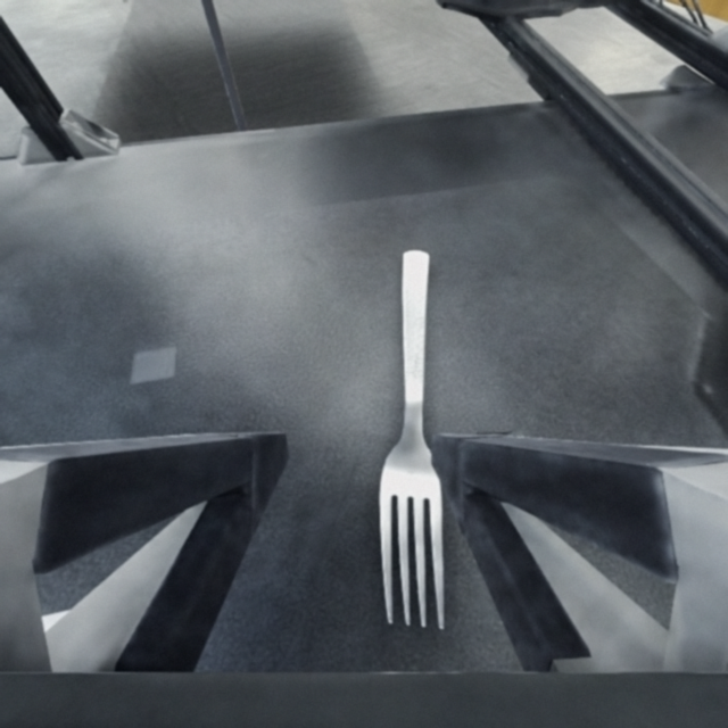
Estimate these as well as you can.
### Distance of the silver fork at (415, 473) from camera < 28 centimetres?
yes

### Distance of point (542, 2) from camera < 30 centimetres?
no

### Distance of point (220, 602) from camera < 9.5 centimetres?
yes

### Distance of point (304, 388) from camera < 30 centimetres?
yes

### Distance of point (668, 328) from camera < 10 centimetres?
no

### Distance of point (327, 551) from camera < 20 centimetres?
yes

